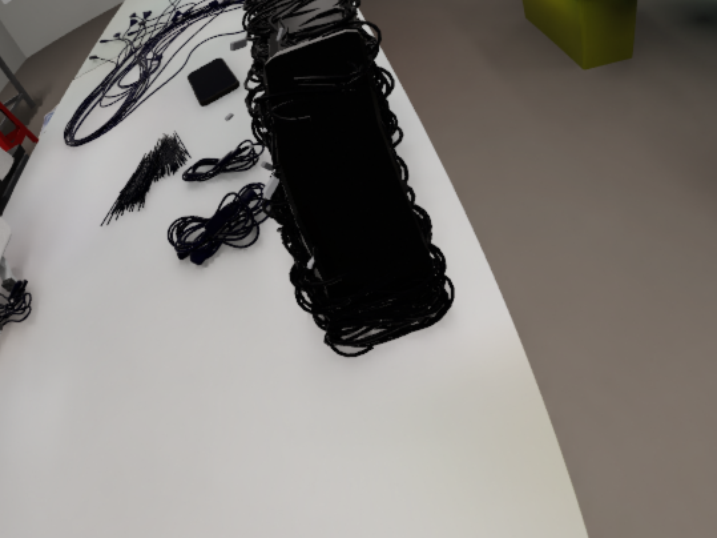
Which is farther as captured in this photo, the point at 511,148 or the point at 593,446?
the point at 511,148

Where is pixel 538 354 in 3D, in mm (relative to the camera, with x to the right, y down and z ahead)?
(425, 203, 1105)

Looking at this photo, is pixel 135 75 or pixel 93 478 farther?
pixel 135 75

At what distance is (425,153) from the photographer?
1.665 feet

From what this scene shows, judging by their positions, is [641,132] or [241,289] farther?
[641,132]

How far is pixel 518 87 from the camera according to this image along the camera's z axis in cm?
171.0

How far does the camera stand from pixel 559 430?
0.98 m

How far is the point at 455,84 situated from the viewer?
1.82 meters

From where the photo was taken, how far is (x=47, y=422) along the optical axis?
42.3 cm

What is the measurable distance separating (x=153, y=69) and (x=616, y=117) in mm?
1440

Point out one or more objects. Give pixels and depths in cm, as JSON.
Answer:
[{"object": "black smartphone", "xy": [225, 81], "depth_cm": 72.0}]

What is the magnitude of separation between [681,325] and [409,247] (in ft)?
3.38

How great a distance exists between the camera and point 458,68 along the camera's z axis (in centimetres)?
188.0

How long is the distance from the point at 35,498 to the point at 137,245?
314 millimetres

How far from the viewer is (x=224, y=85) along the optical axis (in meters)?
0.71

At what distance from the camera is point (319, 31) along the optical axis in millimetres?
354

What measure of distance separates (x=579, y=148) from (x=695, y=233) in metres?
0.47

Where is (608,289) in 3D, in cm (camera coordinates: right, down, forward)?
(63.5, 5.6, 114.6)
